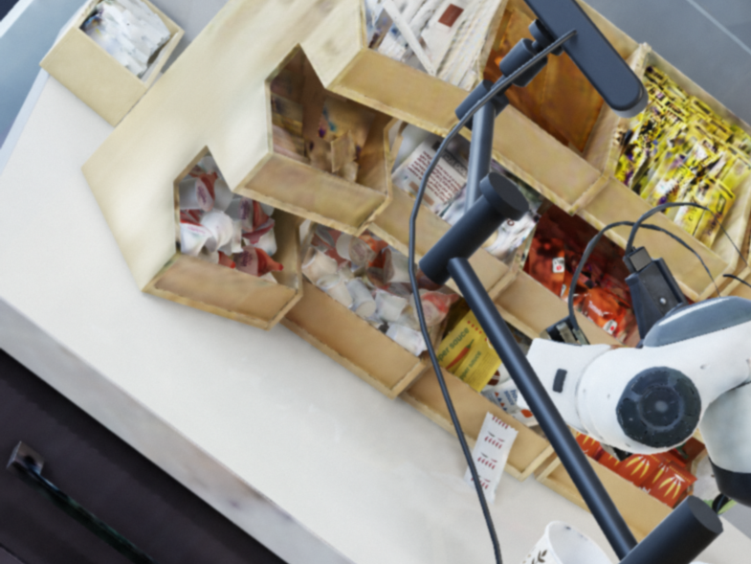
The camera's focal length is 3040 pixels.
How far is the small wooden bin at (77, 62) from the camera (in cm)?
288.8
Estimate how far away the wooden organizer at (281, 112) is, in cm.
274.1
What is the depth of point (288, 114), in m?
2.720
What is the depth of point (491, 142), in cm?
222.3
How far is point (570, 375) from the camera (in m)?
2.661
